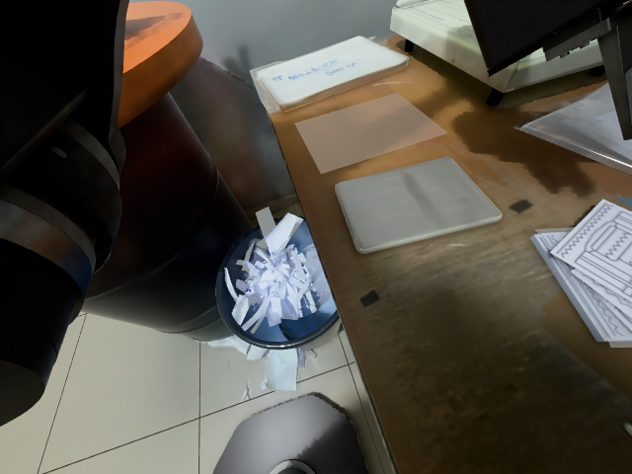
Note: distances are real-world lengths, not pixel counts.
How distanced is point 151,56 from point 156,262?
0.387 m

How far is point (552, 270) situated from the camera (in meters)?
0.192

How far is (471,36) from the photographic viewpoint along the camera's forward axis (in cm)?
31.8

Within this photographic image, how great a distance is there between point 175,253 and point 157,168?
0.199 m

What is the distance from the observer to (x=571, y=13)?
0.117 metres

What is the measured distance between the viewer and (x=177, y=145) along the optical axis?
46.4 cm

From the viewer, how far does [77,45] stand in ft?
0.334

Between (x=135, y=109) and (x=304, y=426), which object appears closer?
(x=135, y=109)

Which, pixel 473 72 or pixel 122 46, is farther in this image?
pixel 473 72

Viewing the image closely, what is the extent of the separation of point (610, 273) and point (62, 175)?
1.149 feet

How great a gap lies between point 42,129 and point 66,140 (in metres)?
0.027

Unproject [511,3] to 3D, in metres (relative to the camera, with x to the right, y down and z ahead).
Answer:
(0.120, -0.143, 0.131)

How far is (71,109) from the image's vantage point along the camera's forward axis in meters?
0.091

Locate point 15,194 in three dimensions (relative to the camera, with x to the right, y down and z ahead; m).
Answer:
(-0.094, -0.013, 0.067)

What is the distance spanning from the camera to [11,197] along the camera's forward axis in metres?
0.066

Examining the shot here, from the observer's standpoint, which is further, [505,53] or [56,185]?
[505,53]

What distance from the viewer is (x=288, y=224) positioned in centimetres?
63.8
